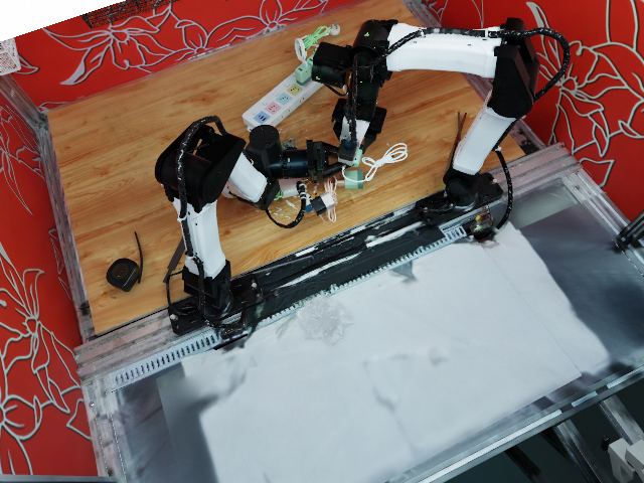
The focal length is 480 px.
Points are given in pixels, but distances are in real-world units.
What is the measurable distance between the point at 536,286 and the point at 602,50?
500mm

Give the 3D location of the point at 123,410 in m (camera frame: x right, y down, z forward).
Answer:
(-0.400, 0.339, 0.959)

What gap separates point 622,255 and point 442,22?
87.1 cm

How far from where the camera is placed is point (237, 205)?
116.5 centimetres

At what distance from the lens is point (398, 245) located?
3.583ft

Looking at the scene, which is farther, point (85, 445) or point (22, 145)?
point (22, 145)

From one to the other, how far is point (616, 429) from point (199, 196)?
88.5 cm

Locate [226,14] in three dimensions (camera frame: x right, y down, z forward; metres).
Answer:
(-0.272, -0.650, 1.364)

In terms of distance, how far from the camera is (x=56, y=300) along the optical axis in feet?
3.424

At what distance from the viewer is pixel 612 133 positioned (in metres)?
1.031

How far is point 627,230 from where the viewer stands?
1043 mm

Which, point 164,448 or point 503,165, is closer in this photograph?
point 164,448

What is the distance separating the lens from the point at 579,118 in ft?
3.624

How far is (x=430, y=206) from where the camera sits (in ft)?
3.644

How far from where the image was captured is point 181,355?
1005 millimetres

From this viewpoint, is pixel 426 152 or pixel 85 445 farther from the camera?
pixel 426 152

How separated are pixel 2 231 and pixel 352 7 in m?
1.140
